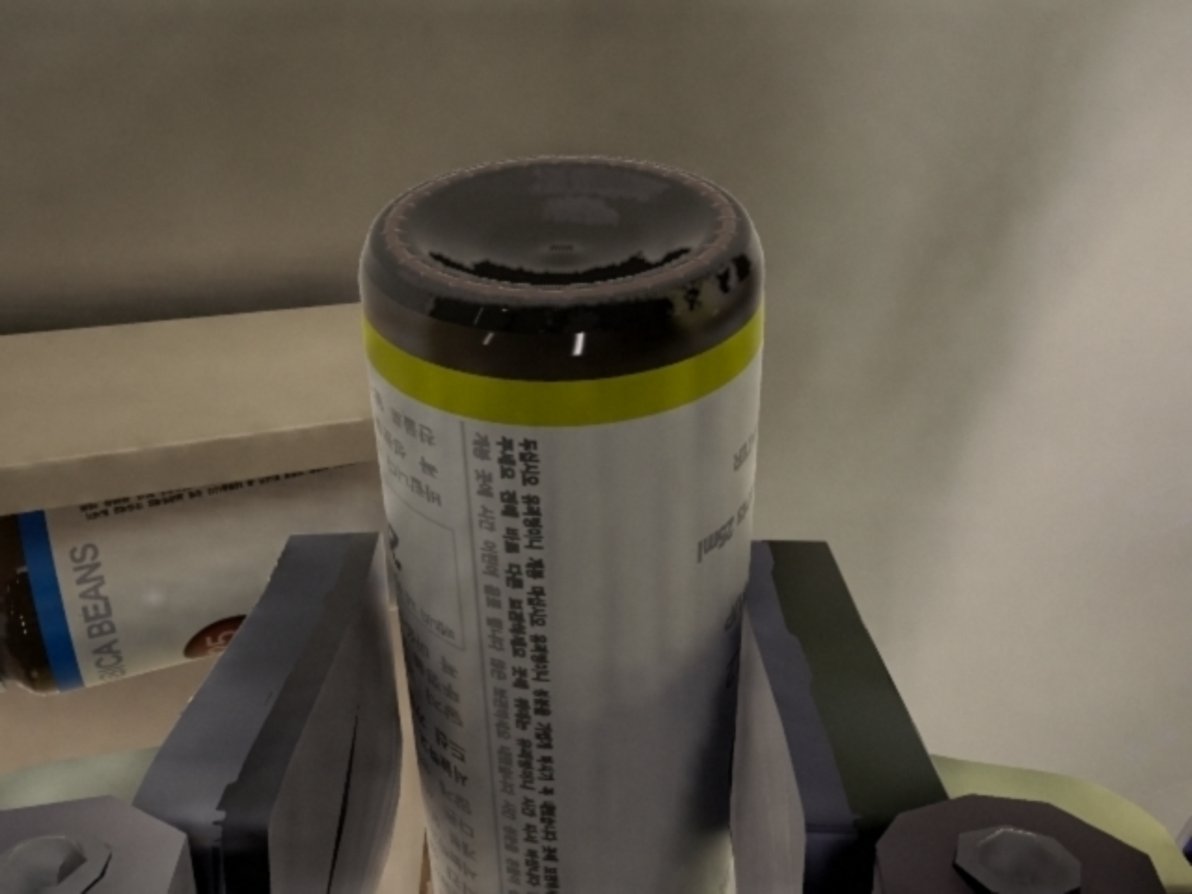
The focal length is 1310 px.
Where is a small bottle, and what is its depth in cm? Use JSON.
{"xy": [591, 360], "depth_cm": 6.8}
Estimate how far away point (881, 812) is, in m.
0.062
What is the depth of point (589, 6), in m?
0.150
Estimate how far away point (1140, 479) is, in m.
0.266
